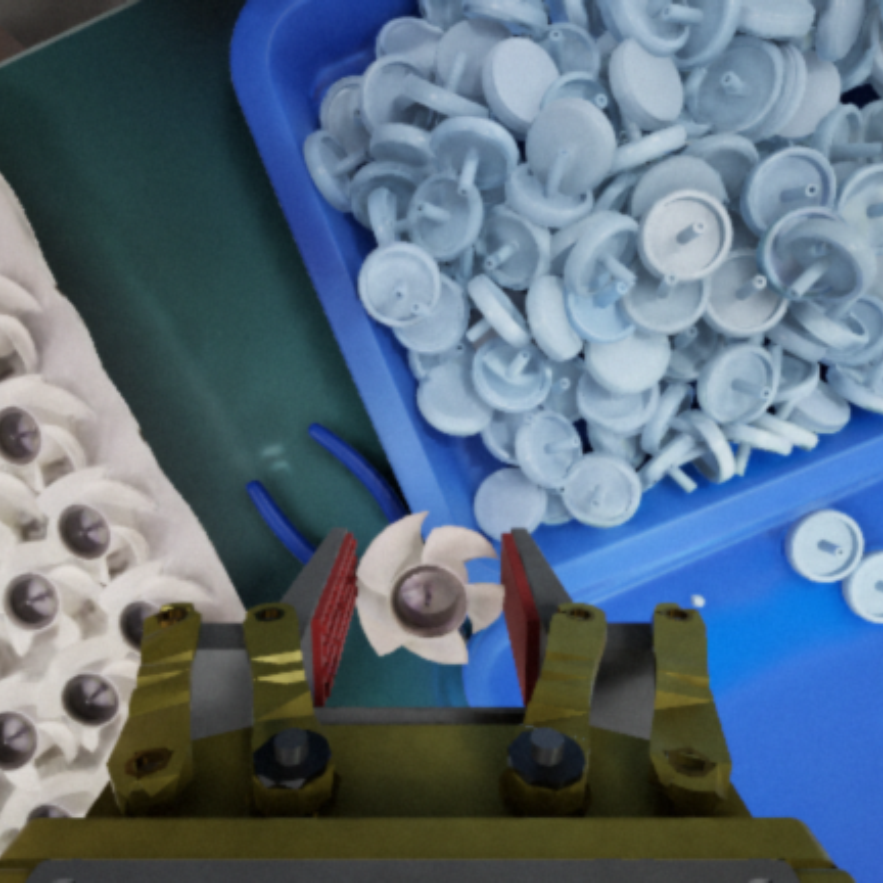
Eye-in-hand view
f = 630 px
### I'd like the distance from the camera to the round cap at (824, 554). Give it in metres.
Approximately 0.274 metres.

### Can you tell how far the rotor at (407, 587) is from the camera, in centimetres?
Close to 19.3 centimetres.

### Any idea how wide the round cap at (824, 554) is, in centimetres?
About 3.3 centimetres.

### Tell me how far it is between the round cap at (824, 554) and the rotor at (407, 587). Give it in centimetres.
Straight line: 19.6 centimetres.

